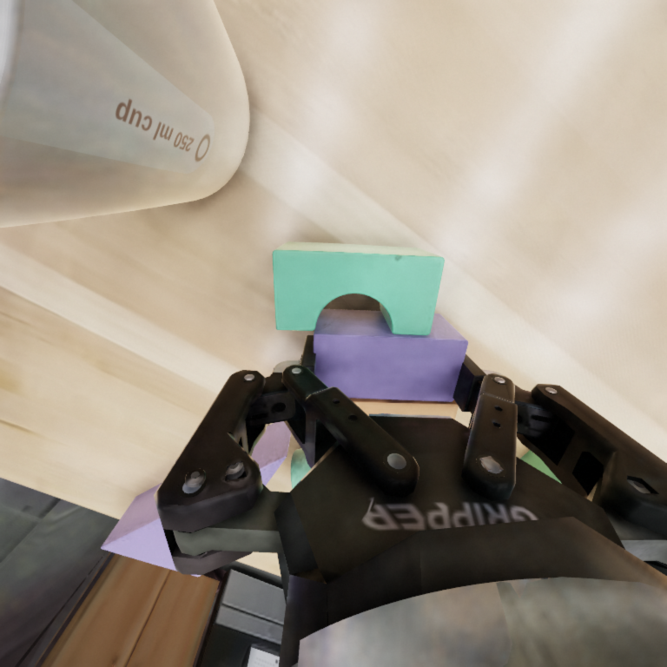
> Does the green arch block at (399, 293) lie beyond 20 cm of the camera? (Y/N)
N
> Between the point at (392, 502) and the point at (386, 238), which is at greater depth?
The point at (386, 238)
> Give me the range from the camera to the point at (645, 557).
About 7.1 cm
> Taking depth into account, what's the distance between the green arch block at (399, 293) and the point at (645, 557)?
About 10.6 cm
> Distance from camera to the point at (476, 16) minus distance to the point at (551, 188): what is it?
About -2.6 cm
